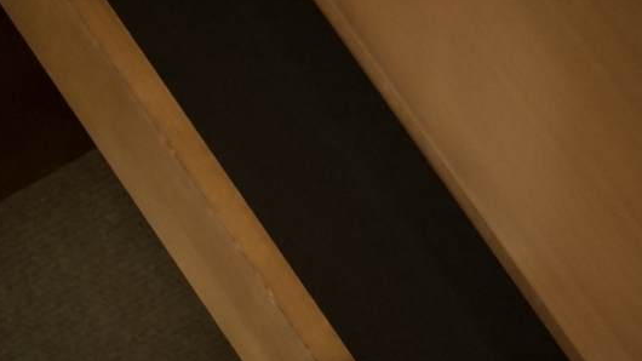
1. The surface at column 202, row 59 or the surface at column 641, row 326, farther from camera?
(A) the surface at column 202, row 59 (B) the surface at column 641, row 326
A
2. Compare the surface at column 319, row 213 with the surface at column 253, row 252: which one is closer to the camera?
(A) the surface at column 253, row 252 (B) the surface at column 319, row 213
A
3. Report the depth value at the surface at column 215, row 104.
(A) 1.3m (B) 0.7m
A
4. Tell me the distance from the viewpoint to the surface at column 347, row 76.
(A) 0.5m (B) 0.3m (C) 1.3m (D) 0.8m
C
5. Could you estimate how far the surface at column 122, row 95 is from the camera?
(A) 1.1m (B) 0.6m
A
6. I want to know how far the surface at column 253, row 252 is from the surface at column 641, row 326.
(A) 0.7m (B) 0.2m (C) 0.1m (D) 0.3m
B
